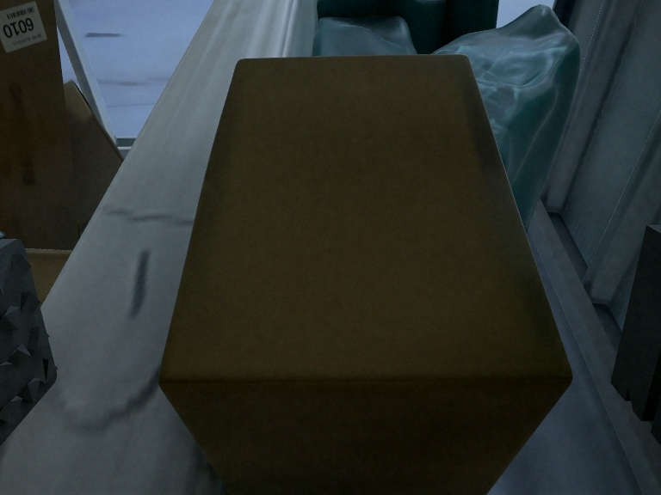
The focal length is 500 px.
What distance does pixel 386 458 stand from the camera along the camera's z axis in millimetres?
86

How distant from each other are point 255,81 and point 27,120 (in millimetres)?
572

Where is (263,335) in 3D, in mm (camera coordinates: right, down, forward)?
(-9, 12, 70)

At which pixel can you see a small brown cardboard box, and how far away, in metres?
(338, 320), 0.071 metres

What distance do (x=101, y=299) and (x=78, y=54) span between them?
80.3 cm

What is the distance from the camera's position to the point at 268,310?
72 mm

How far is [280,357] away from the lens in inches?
2.65

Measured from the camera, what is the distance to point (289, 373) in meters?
0.07

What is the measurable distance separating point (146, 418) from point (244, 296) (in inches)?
1.94

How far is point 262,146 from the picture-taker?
0.10 meters

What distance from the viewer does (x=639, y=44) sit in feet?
1.81

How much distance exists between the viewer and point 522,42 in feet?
1.37

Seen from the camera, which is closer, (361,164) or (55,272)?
(361,164)

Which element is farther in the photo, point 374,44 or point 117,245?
point 374,44

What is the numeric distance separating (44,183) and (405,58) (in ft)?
2.01

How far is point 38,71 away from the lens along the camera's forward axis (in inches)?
22.41

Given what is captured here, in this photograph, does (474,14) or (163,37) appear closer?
(474,14)

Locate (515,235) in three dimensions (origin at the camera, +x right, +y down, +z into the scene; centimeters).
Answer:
(3.0, -0.2, 8.0)
